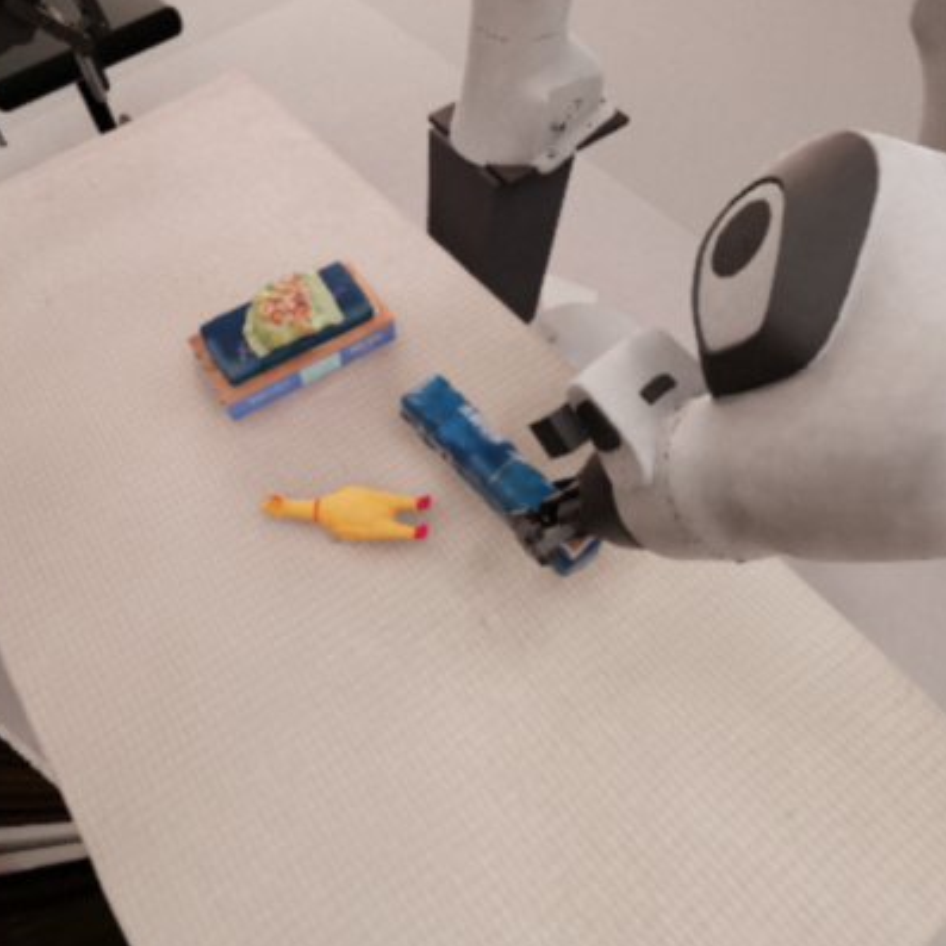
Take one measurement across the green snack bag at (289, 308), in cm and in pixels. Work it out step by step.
Physical span ≈ 9.5 cm
Opposite edges: (243, 329), (328, 291)
Span in pixels = √((328 − 243)² + (329 − 291)²) = 93 px
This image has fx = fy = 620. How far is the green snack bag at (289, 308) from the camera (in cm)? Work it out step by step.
Depth = focal length × physical span / span in pixels = 620 × 9.5 / 93 = 63.3 cm
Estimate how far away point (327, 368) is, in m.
0.655
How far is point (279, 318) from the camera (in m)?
0.602
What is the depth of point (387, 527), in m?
0.553
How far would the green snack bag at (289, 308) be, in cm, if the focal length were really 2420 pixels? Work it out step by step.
Depth = focal length × physical span / span in pixels = 2420 × 9.5 / 93 = 247.2 cm
